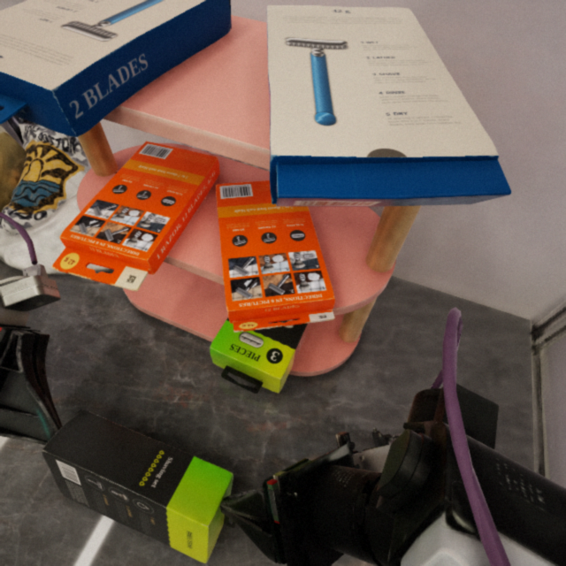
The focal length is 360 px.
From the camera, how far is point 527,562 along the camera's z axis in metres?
0.13

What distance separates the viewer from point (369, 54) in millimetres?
235

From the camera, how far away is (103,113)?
234 millimetres

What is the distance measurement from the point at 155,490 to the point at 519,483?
0.979ft

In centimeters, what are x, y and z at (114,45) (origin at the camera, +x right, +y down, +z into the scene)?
(-10.8, -15.2, 22.8)

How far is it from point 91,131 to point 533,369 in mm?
725

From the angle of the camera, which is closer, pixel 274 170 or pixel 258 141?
pixel 274 170

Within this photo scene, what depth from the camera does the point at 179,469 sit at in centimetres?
34.8

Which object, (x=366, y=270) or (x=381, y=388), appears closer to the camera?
(x=366, y=270)

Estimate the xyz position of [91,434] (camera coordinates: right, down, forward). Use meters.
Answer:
(-0.195, 0.154, 0.362)

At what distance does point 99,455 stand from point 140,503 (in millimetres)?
61

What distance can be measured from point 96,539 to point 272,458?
21.0 cm

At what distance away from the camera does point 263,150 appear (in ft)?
0.74

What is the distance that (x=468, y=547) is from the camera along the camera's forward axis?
0.13 meters

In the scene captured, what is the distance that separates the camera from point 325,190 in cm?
16.7

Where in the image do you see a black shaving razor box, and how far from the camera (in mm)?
(130, 470), 340 mm

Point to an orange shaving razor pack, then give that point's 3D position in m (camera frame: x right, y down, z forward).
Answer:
[289,271], at (0.006, -0.011, 0.345)

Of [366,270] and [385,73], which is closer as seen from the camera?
[385,73]

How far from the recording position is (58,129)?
22.4 centimetres
